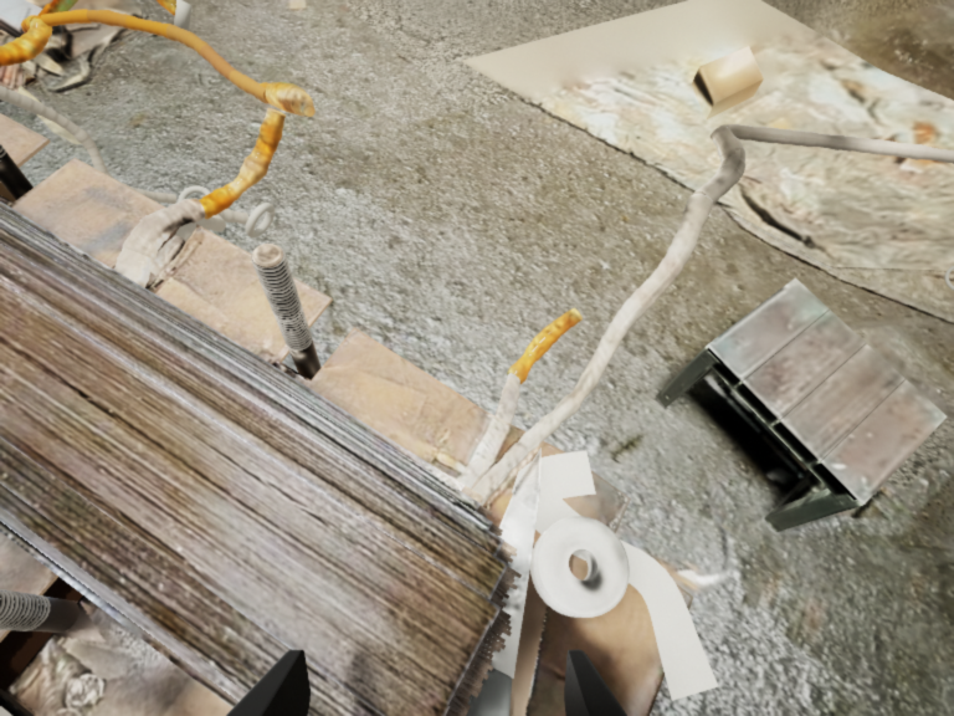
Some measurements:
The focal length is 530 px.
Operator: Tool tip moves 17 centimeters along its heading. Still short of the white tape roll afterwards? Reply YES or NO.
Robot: NO.
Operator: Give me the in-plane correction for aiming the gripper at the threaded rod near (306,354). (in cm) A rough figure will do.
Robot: Left by 7 centimeters, then up by 1 centimeter.
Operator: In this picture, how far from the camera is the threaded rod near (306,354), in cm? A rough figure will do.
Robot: Around 25 centimeters.
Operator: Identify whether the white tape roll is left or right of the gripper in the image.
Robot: Right.
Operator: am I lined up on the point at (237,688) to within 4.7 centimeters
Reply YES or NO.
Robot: NO.
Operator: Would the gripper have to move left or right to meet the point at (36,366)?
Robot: Left.
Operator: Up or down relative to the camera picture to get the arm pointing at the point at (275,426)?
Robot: Up.
